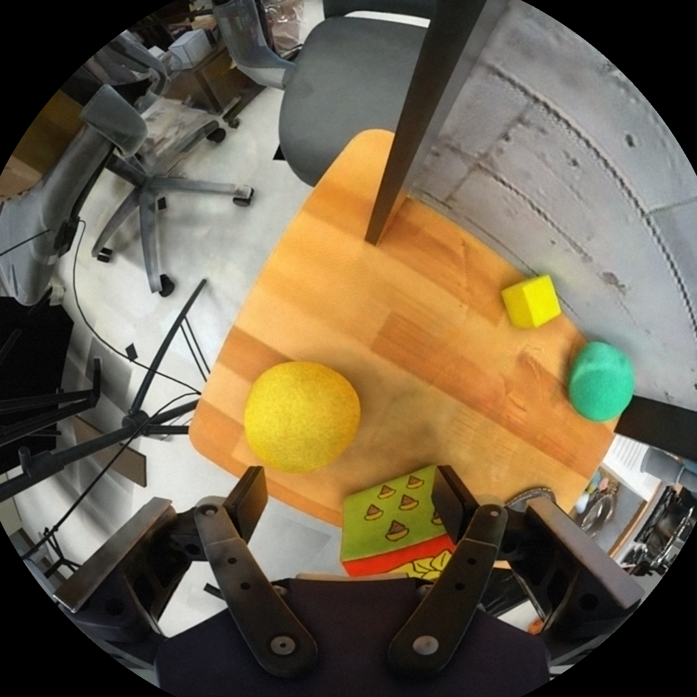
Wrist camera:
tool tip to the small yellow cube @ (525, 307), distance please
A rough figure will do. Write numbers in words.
Fifteen centimetres
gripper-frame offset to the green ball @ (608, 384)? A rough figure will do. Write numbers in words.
Right by nineteen centimetres, up by four centimetres and forward by one centimetre
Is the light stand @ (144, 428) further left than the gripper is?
Yep
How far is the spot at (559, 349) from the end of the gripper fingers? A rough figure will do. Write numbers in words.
Twenty centimetres
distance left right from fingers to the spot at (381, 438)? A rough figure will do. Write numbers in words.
Right by two centimetres
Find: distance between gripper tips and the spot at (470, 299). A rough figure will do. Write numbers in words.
Fourteen centimetres
